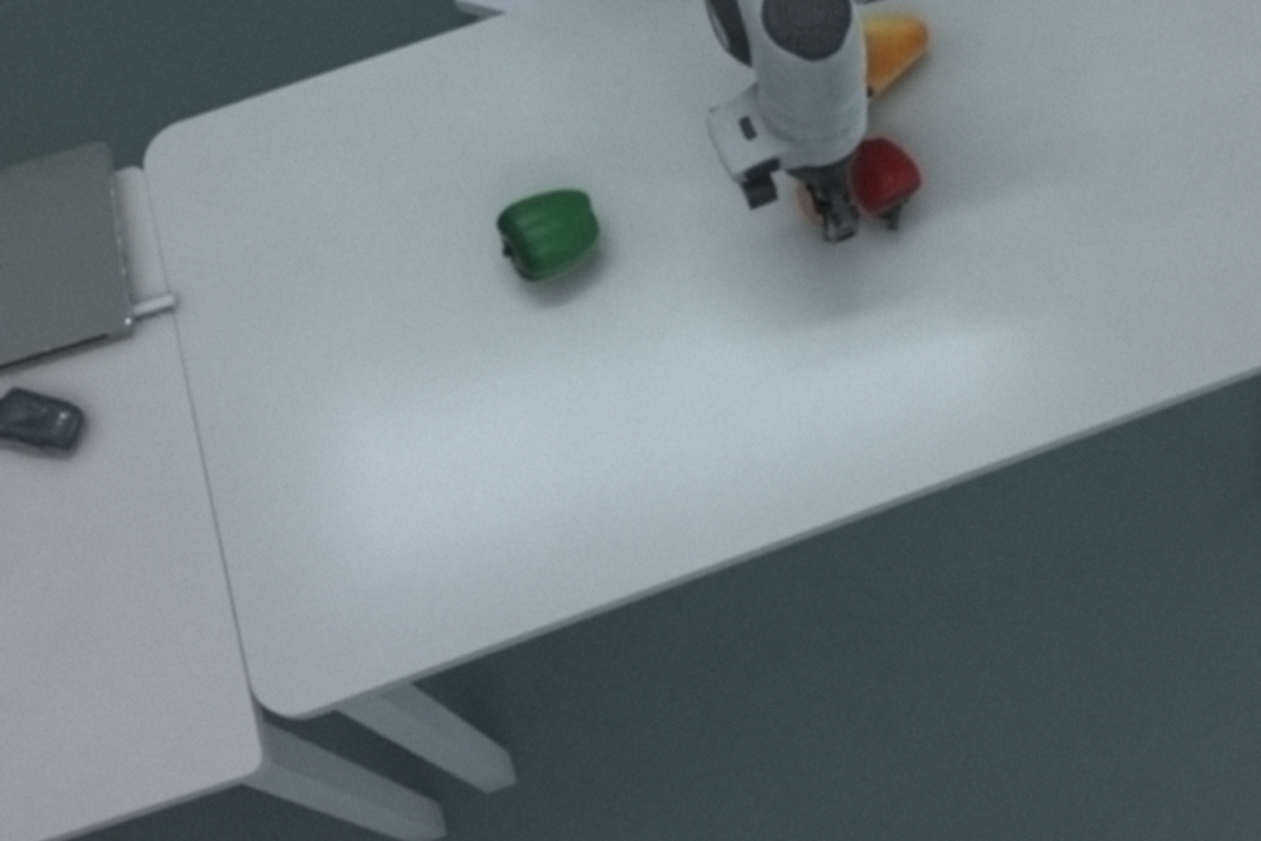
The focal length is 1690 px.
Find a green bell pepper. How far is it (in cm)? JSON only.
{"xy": [534, 244], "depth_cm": 150.5}
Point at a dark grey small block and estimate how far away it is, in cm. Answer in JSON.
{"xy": [30, 408], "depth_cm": 152.9}
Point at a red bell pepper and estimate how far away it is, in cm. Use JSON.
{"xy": [886, 187], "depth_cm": 152.0}
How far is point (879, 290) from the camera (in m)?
1.540
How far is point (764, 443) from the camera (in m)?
1.485
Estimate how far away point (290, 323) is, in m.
1.572
